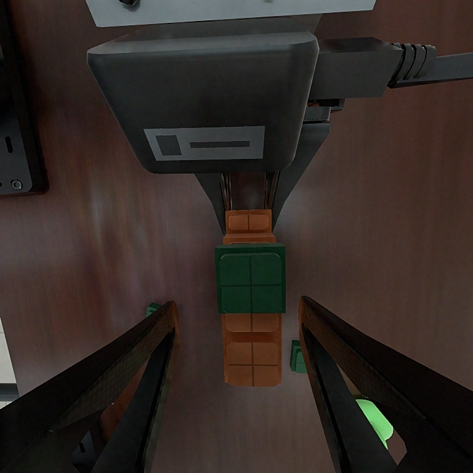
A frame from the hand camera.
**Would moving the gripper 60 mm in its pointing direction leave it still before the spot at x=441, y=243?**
Yes

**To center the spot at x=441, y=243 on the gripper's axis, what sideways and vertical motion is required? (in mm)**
Right by 206 mm / down by 11 mm

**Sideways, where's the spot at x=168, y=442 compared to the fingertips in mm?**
Left by 87 mm

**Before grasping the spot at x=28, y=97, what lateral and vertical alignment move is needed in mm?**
Left by 206 mm / up by 123 mm

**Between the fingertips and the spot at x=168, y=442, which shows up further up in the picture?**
The fingertips

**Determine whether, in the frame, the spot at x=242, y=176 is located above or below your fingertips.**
Above

